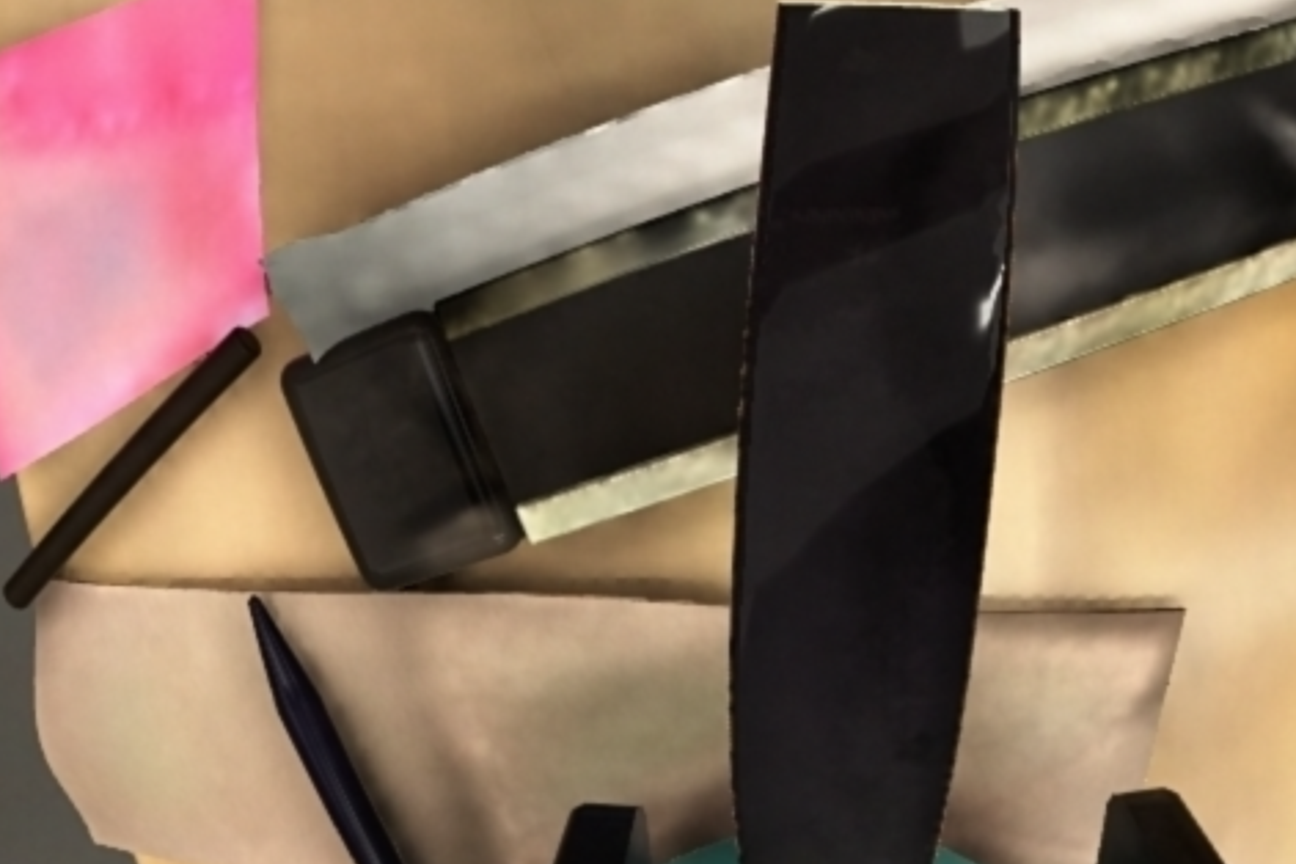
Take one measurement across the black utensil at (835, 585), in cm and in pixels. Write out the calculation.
True span: about 2.2 cm
Opposite edges: (732, 578), (979, 597)
Apparent span = sqrt((979 - 732)^2 + (597 - 578)^2) = 248 px
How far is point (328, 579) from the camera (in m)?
0.161
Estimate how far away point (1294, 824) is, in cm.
17.6
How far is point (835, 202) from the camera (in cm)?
6.6
